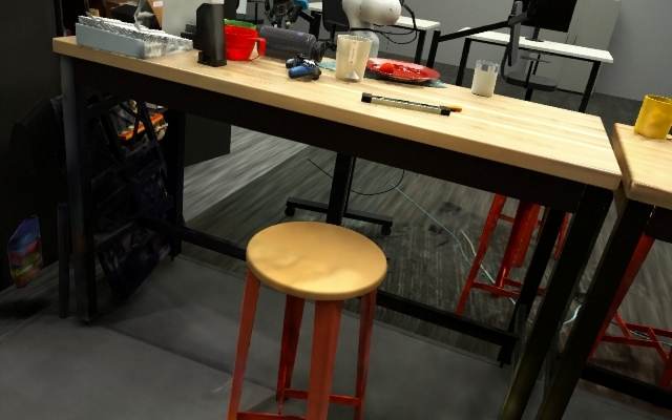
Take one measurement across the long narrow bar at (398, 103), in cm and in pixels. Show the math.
True span ≈ 22.4 cm
Opposite edges: (362, 97), (450, 112)
Apparent span = √((450 - 362)² + (112 - 97)²) = 89 px
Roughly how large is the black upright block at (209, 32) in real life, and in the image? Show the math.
True span ≈ 16.2 cm
Opposite edges: (208, 3), (211, 67)
Apparent span = √((211 - 208)² + (67 - 3)²) = 64 px
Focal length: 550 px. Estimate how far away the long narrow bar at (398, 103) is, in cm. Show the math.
Distance from the camera = focal length × true span / apparent span = 550 × 22.4 / 89 = 138.4 cm
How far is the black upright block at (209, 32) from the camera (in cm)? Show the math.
Distance from the camera = focal length × true span / apparent span = 550 × 16.2 / 64 = 139.2 cm
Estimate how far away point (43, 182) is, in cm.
199.0
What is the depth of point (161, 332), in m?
1.978
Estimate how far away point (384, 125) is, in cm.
128.5
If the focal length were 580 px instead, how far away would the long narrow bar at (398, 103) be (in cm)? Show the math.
Distance from the camera = focal length × true span / apparent span = 580 × 22.4 / 89 = 146.0 cm
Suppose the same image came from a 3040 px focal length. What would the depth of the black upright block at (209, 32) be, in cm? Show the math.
Distance from the camera = focal length × true span / apparent span = 3040 × 16.2 / 64 = 769.5 cm
